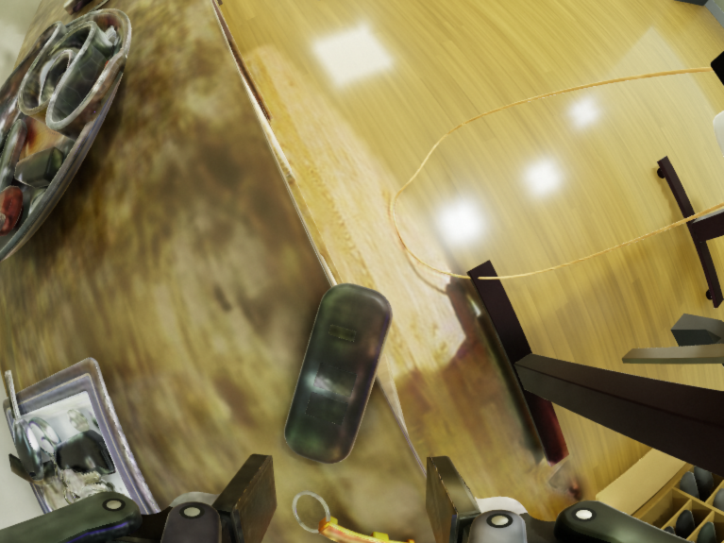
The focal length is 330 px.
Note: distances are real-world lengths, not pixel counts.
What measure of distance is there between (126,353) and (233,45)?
805 mm

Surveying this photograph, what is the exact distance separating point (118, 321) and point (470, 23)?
1.512 metres

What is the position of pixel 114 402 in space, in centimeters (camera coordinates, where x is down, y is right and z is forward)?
(8.8, -16.6, 16.5)

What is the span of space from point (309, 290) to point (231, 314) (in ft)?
0.150

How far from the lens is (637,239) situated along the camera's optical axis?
0.517 meters

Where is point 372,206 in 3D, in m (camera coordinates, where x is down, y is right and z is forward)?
(-0.191, 0.031, 0.957)

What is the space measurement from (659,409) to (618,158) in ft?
3.575

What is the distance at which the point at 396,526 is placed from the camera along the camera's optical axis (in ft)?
0.490

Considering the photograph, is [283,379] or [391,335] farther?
[391,335]

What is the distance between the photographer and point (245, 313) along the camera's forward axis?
170mm

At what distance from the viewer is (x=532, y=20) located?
105.2cm

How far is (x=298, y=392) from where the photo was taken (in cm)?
15.1

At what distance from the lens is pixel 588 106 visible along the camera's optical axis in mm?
982

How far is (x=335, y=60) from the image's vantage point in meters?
1.040

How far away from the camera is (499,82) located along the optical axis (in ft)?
3.294

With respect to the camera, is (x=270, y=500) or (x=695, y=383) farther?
(x=695, y=383)
